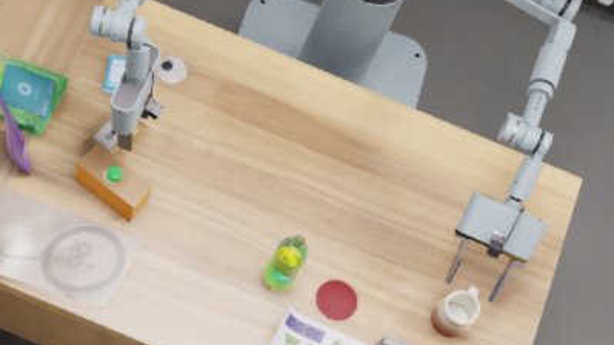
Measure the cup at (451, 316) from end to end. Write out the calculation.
True size ≈ 11.8 cm
Edges: (437, 331), (478, 290)
Apparent size = √((478 − 437)² + (331 − 290)²) = 58 px
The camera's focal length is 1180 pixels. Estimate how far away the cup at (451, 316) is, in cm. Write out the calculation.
Depth = focal length × true size ÷ apparent size = 1180 × 11.8 ÷ 58 = 240.1 cm
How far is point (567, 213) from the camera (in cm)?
257.9
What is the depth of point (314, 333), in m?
2.42
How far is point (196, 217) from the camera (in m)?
2.48
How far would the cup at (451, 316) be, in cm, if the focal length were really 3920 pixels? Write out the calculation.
Depth = focal length × true size ÷ apparent size = 3920 × 11.8 ÷ 58 = 797.5 cm
